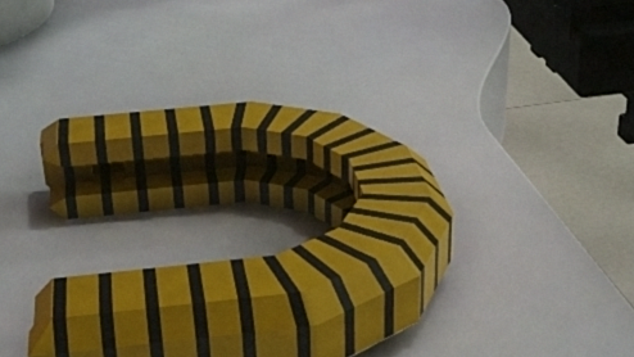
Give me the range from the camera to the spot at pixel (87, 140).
0.191 m.
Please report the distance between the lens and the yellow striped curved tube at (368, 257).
0.160 m.
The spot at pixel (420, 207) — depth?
0.171 m.
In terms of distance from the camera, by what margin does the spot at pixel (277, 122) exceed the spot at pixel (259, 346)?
0.043 m.
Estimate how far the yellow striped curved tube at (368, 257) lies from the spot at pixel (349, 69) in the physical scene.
0.092 m.
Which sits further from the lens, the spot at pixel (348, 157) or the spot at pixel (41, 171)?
The spot at pixel (41, 171).
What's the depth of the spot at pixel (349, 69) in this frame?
0.246 m.
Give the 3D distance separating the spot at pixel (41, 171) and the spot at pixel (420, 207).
0.073 m.
